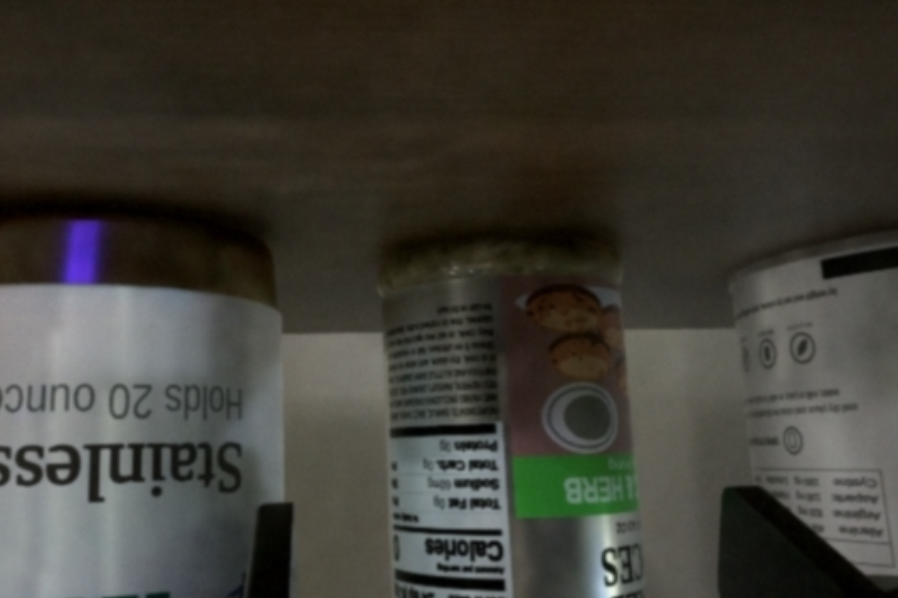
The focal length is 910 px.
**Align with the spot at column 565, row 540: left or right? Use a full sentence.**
The side of the gripper that the spot at column 565, row 540 is on is the right.

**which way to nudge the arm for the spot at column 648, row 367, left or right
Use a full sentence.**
Relative to my fingers, the spot at column 648, row 367 is on my right.

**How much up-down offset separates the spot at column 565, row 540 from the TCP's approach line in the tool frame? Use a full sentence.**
In the tool frame, the up-or-down offset from the tool line to the spot at column 565, row 540 is 0.006 m down.

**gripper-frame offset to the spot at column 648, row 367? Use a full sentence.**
The gripper should go 0.130 m right, 0.049 m down and 0.280 m forward.

